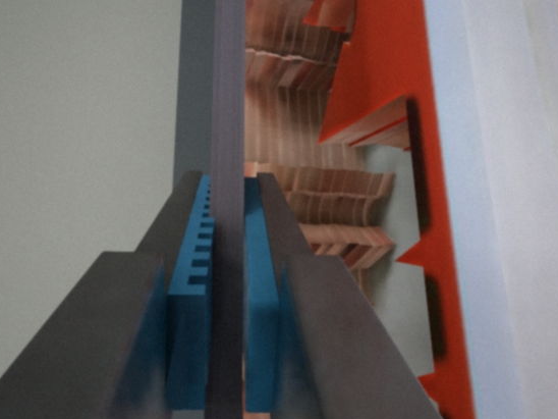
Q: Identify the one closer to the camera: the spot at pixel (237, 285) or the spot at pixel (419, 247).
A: The spot at pixel (237, 285)
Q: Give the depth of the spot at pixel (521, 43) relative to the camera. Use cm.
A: About 8.4 cm
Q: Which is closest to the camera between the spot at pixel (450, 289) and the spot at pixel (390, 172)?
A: The spot at pixel (450, 289)
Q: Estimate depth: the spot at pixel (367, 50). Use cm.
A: About 12.3 cm
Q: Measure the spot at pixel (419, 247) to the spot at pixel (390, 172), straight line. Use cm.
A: About 32.1 cm
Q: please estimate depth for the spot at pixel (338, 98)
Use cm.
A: About 14.3 cm
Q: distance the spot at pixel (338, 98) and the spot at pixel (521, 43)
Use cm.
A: About 6.6 cm
